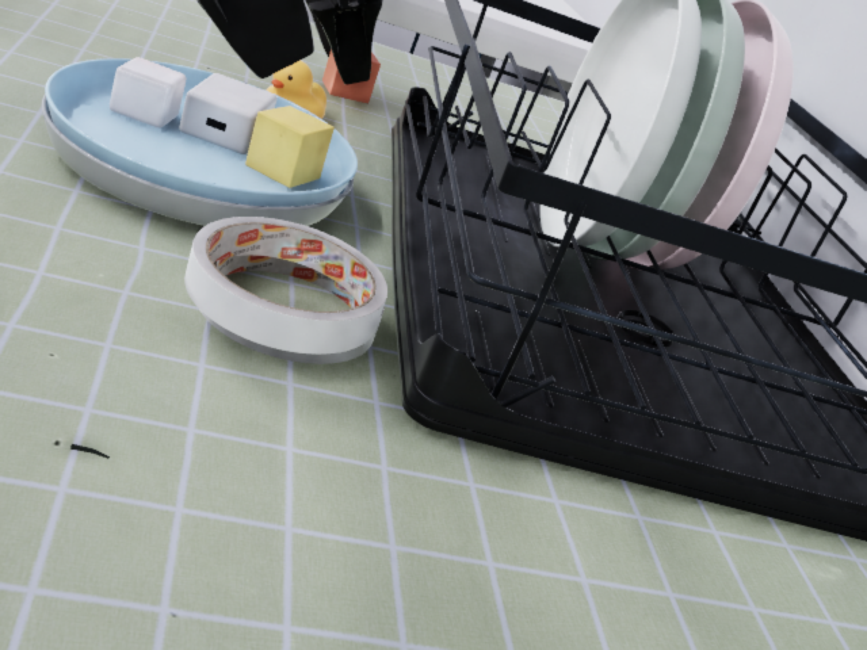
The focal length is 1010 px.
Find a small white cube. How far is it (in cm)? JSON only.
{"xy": [153, 94], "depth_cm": 60.0}
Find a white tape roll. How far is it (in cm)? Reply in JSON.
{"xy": [251, 236], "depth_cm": 49.1}
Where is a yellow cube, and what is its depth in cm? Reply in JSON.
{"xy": [279, 153], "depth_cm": 59.2}
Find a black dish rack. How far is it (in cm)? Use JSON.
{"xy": [595, 345], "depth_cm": 55.8}
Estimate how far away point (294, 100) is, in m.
0.734
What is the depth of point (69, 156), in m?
0.539
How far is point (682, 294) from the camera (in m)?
0.673
